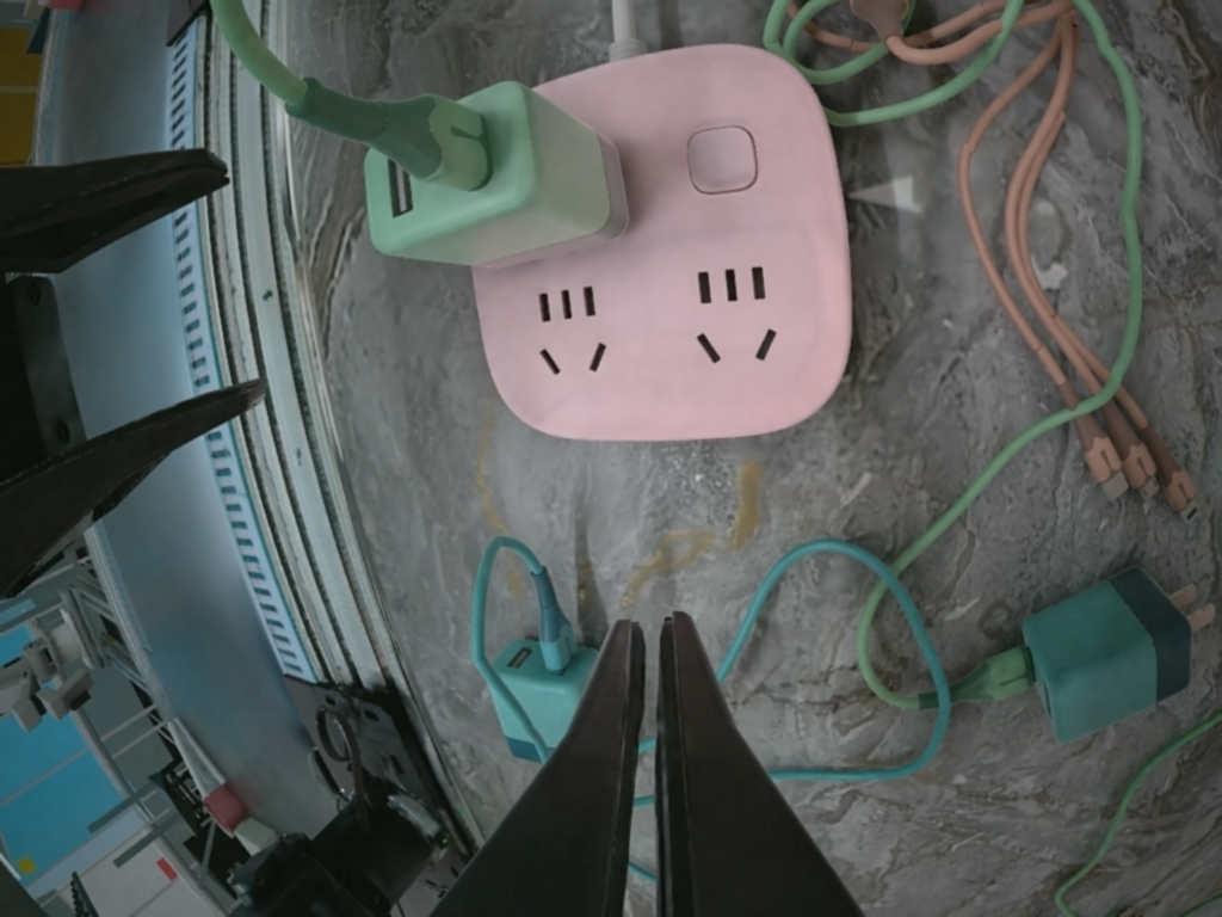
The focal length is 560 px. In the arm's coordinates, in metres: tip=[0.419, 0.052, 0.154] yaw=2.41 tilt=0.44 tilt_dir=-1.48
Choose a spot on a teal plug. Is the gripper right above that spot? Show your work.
Teal plug: at (1087, 635)
Spot straight below the gripper: (723, 500)
Error right in the picture ≈ 0.116 m
Error up in the picture ≈ -0.018 m
Picture right, in the arm's axes = (cos(yaw), sin(yaw)) = (cos(2.41), sin(2.41)) = (-0.744, 0.668)
Picture up, in the arm's axes = (-sin(yaw), cos(yaw)) = (-0.668, -0.744)
Move = error right * picture right + error up * picture up = 0.116 * (-0.744, 0.668) + (-0.018) * (-0.668, -0.744) = (-0.074, 0.091) m
New position = tip + move = (0.419, 0.052) + (-0.074, 0.091) = (0.345, 0.143) m
Distance to move = sqrt((-0.074)^2 + 0.091^2) = 0.117 m
Lined up (within 0.02 m)? 0.117 >= 0.02, so no
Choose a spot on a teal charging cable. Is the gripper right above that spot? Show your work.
Teal charging cable: at (797, 554)
Spot straight below the gripper: (723, 500)
Error right in the picture ≈ 0.025 m
Error up in the picture ≈ -0.013 m
Picture right, in the arm's axes = (cos(yaw), sin(yaw)) = (cos(2.41), sin(2.41)) = (-0.744, 0.668)
Picture up, in the arm's axes = (-sin(yaw), cos(yaw)) = (-0.668, -0.744)
Move = error right * picture right + error up * picture up = 0.025 * (-0.744, 0.668) + (-0.013) * (-0.668, -0.744) = (-0.010, 0.026) m
New position = tip + move = (0.419, 0.052) + (-0.010, 0.026) = (0.409, 0.078) m
Distance to move = sqrt((-0.010)^2 + 0.026^2) = 0.028 m
Lined up (within 0.02 m)? 0.028 >= 0.02, so no
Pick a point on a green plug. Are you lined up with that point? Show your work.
Green plug: at (507, 147)
Spot straight below the gripper: (723, 500)
Error right in the picture ≈ -0.024 m
Error up in the picture ≈ 0.088 m
Picture right, in the arm's axes = (cos(yaw), sin(yaw)) = (cos(2.41), sin(2.41)) = (-0.744, 0.668)
Picture up, in the arm's axes = (-sin(yaw), cos(yaw)) = (-0.668, -0.744)
Move = error right * picture right + error up * picture up = -0.024 * (-0.744, 0.668) + 0.088 * (-0.668, -0.744) = (-0.041, -0.082) m
New position = tip + move = (0.419, 0.052) + (-0.041, -0.082) = (0.378, -0.030) m
Distance to move = sqrt((-0.041)^2 + (-0.082)^2) = 0.092 m
Lined up (within 0.02 m)? 0.092 >= 0.02, so no
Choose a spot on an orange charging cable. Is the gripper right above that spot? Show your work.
Orange charging cable: at (1068, 49)
Spot straight below the gripper: (723, 500)
Error right in the picture ≈ 0.100 m
Error up in the picture ≈ 0.141 m
Picture right, in the arm's axes = (cos(yaw), sin(yaw)) = (cos(2.41), sin(2.41)) = (-0.744, 0.668)
Picture up, in the arm's axes = (-sin(yaw), cos(yaw)) = (-0.668, -0.744)
Move = error right * picture right + error up * picture up = 0.100 * (-0.744, 0.668) + 0.141 * (-0.668, -0.744) = (-0.169, -0.038) m
New position = tip + move = (0.419, 0.052) + (-0.169, -0.038) = (0.250, 0.014) m
Distance to move = sqrt((-0.169)^2 + (-0.038)^2) = 0.173 m
Lined up (within 0.02 m)? 0.173 >= 0.02, so no
